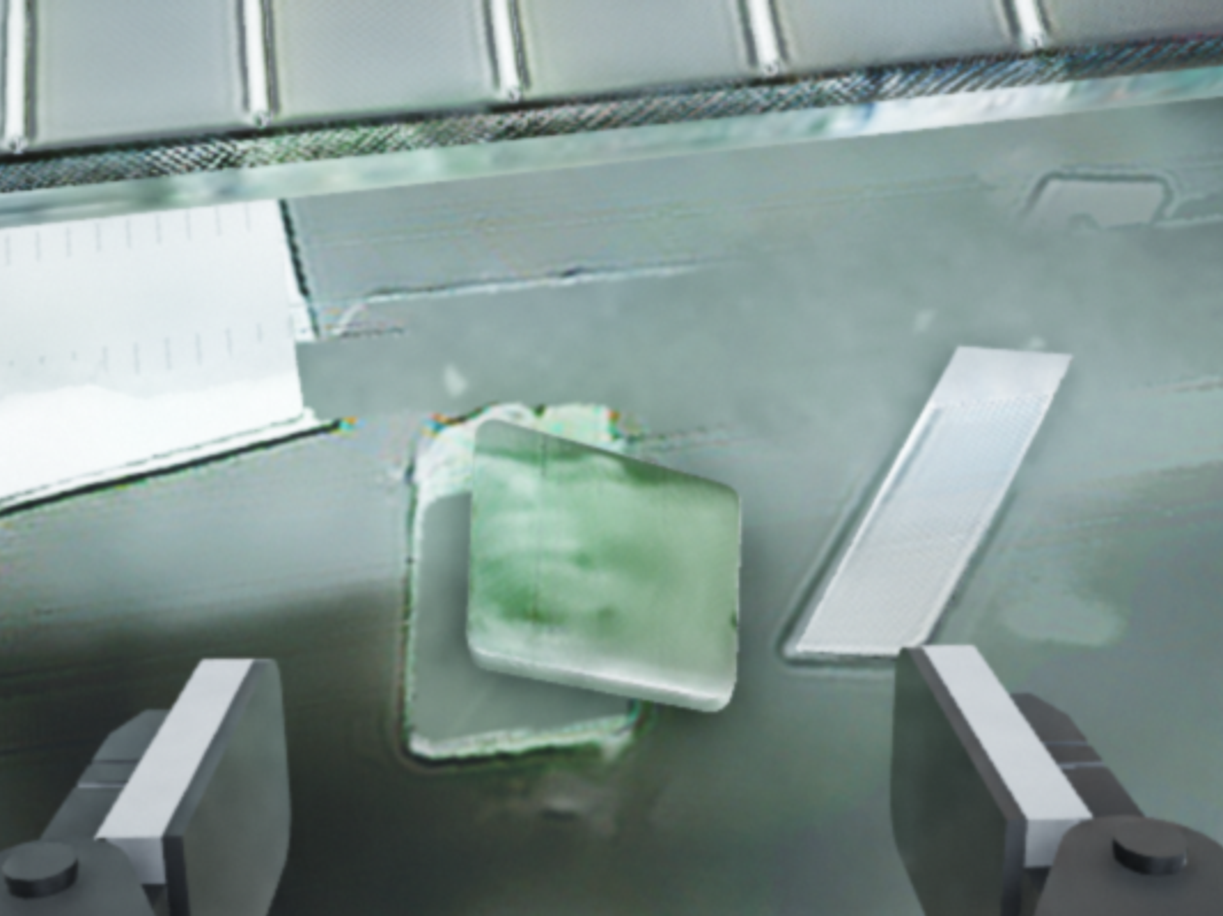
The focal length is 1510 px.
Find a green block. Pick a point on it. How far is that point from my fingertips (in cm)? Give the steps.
Where the fingertips would meet: at (589, 746), depth: about 15.1 cm
Green block: at (611, 584), depth: about 21.8 cm
Ahead = object depth - fingertip depth = 21.8 - 15.1 = 6.7 cm
Right of the fingertips: about 0.3 cm
Down from the fingertips: about -1.1 cm
Distance = sqrt(ahead^2 + right^2 + down^2) = sqrt(6.7^2 + 0.3^2 + (-1.1)^2) = 6.8 cm
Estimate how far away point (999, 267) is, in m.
0.255
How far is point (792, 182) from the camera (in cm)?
26.1
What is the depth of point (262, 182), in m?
0.139
